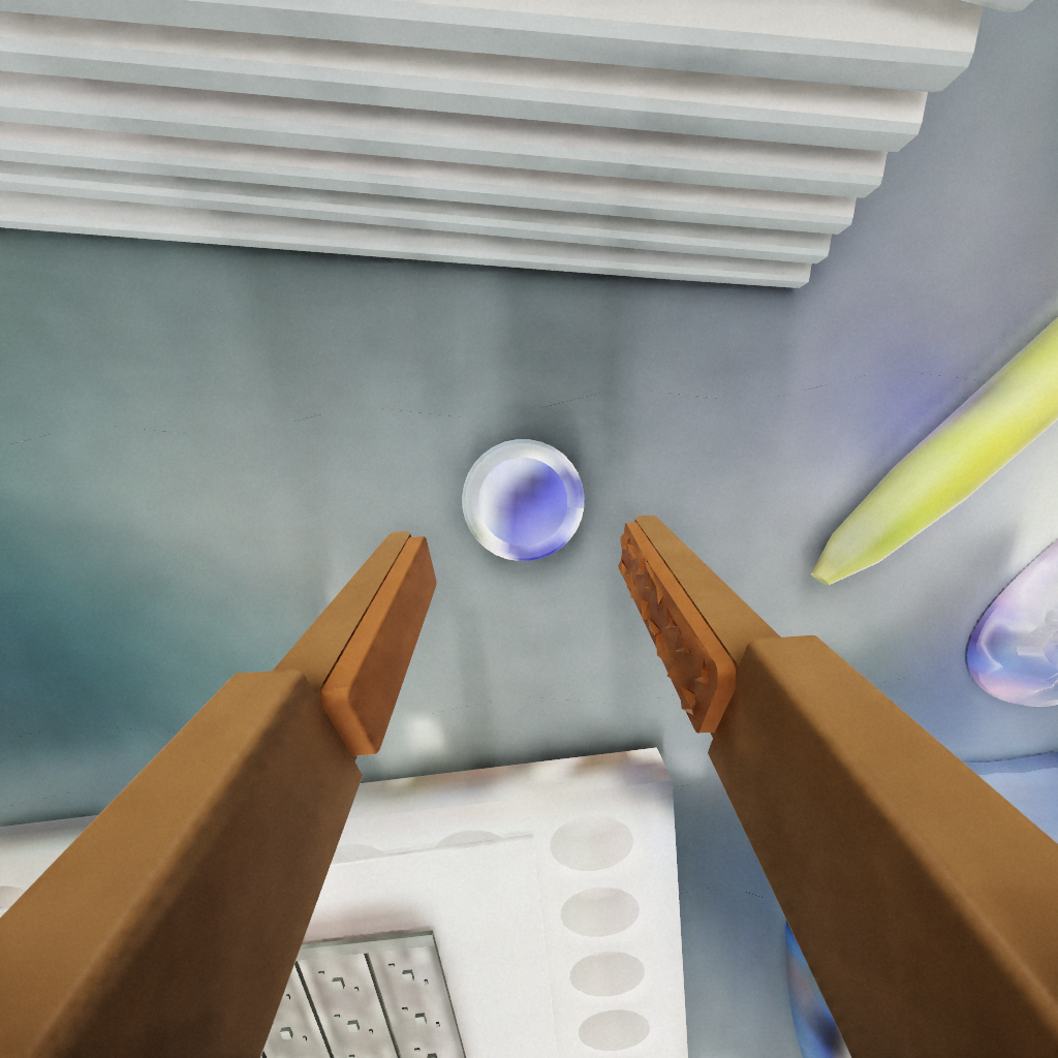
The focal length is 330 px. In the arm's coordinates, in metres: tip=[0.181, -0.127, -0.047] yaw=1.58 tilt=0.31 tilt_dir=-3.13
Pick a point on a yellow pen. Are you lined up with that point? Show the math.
Yellow pen: pixel (932, 481)
Where the gripper would land: (524, 537)
Offset right in the picture ≈ 0.104 m
Offset up in the picture ≈ 0.007 m
Picture right, in the arm's axes = (cos(yaw), sin(yaw)) = (cos(1.58), sin(1.58)) = (-0.009, 1.000)
Picture up, in the arm's axes = (-sin(yaw), cos(yaw)) = (-1.000, -0.009)
Move = offset right × picture right + offset up × picture up = 0.104 × (-0.009, 1.000) + 0.007 × (-1.000, -0.009) = (-0.008, 0.104) m
Target = tip + move = (0.181, -0.127) + (-0.008, 0.104) = (0.173, -0.023) m
Length of the move = √((-0.008)² + 0.104²) = 0.104 m
Lined up (within 0.02 m)? 0.104 ≥ 0.02, so no
